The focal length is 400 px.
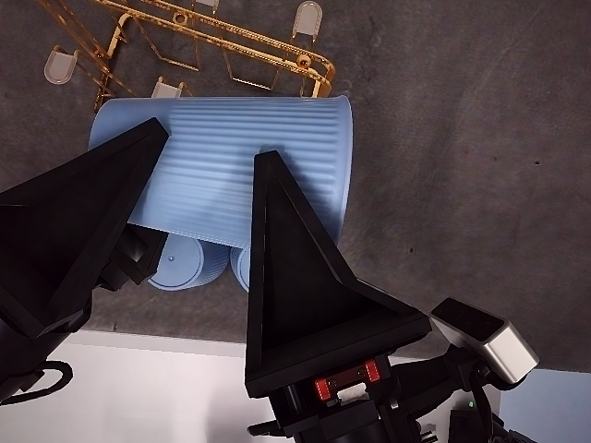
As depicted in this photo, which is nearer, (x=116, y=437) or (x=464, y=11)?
(x=116, y=437)

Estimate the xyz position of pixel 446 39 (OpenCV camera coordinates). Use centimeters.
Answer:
(17.7, -21.4, 47.4)

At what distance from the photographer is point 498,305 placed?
1.582 ft

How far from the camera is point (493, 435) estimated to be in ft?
1.362

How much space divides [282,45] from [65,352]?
0.392 m

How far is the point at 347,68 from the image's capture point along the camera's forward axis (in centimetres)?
46.5

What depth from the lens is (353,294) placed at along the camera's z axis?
0.495 ft

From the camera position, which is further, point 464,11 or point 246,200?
point 464,11

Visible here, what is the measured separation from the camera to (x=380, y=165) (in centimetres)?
47.0

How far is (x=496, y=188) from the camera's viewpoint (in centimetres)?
48.1

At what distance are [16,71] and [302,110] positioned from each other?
42.1cm

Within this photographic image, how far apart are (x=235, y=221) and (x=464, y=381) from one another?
125 mm

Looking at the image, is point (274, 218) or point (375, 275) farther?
point (375, 275)

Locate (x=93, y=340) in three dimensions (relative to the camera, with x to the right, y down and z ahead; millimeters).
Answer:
(-222, 130, 444)

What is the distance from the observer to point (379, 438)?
182 mm

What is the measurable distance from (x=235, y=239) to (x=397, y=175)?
0.331m

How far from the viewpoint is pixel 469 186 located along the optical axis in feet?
1.568
